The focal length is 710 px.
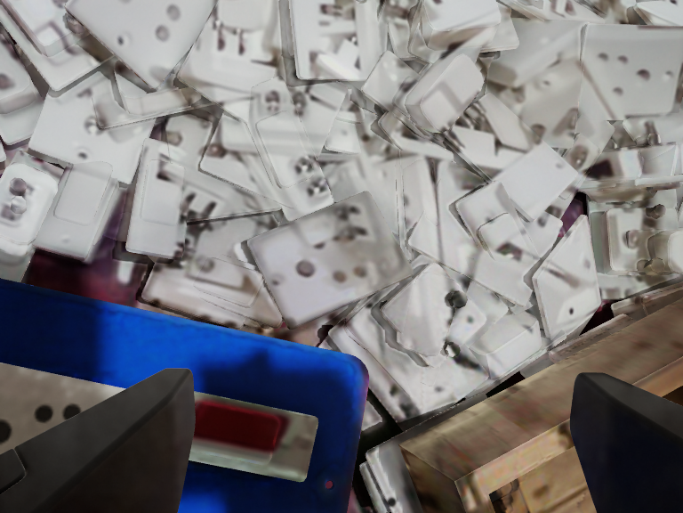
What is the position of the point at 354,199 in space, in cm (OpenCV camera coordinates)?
(0.5, -2.4, 30.2)

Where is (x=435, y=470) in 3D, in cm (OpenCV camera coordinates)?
(3.2, 7.3, 24.3)

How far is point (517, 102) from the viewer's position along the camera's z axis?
0.333 meters

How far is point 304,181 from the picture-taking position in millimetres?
295

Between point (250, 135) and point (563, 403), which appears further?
point (250, 135)

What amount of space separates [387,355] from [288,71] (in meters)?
0.126

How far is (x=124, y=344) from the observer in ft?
0.829

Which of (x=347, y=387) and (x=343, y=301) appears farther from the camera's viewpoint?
(x=343, y=301)

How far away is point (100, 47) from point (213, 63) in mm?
47

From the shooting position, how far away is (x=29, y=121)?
0.298m

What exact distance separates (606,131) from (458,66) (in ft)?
0.294

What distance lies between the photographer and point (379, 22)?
0.312 metres

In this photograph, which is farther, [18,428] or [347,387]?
[347,387]

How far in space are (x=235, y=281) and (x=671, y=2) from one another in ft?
0.860

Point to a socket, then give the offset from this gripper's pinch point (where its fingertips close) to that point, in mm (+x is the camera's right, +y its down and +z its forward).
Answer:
(301, 281), offset (-23, -13, 174)

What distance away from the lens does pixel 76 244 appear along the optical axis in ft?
0.939

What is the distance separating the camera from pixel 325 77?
28.9 cm

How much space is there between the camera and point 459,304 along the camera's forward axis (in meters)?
0.282
